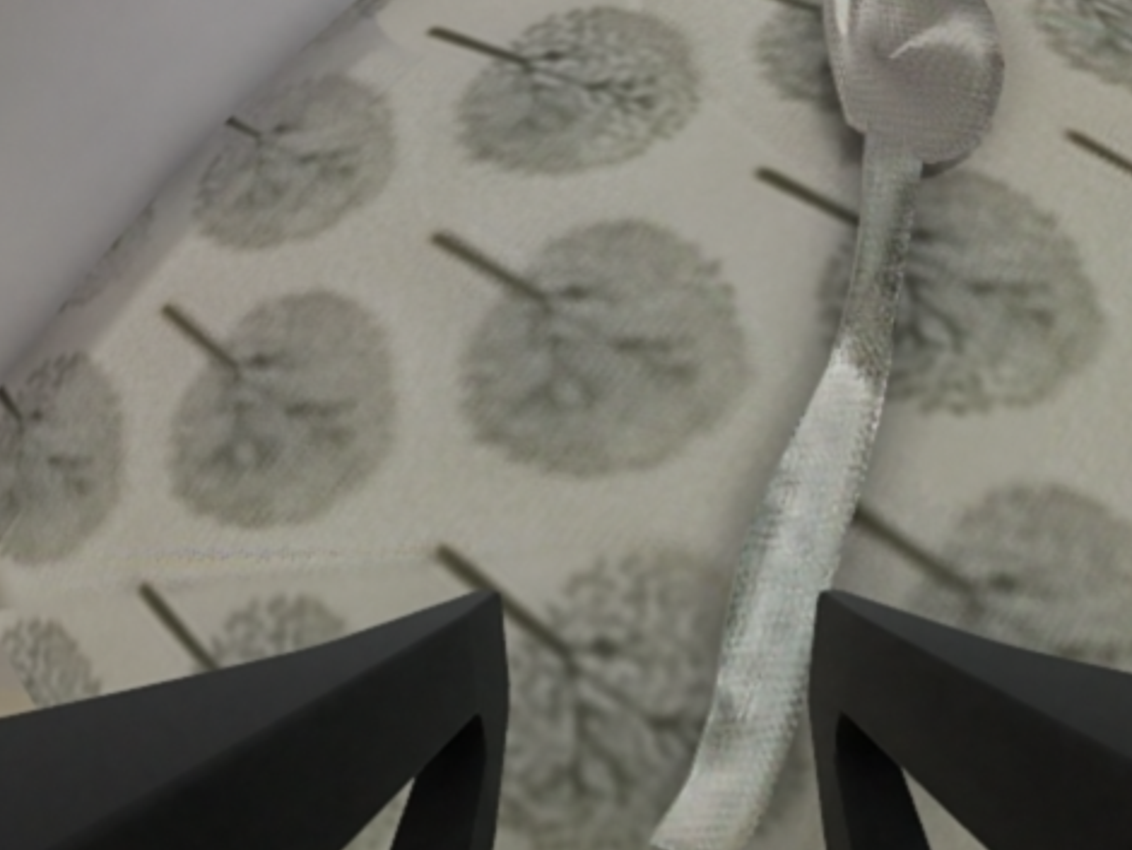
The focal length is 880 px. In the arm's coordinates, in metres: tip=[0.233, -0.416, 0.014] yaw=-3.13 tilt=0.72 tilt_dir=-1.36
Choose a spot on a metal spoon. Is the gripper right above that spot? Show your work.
Metal spoon: pixel (950, 63)
Spot straight below the gripper: (701, 680)
Offset right in the picture ≈ 0.053 m
Offset up in the picture ≈ 0.115 m
Picture right, in the arm's axes = (cos(yaw), sin(yaw)) = (cos(-3.13), sin(-3.13)) = (-1.000, -0.012)
Picture up, in the arm's axes = (-sin(yaw), cos(yaw)) = (0.012, -1.000)
Move = offset right * picture right + offset up * picture up = 0.053 * (-1.000, -0.012) + 0.115 * (0.012, -1.000) = (-0.052, -0.116) m
New position = tip + move = (0.233, -0.416) + (-0.052, -0.116) = (0.181, -0.532) m
Length of the move = sqrt((-0.052)^2 + (-0.116)^2) = 0.127 m
Lined up (within 0.02 m)? 0.127 >= 0.02, so no
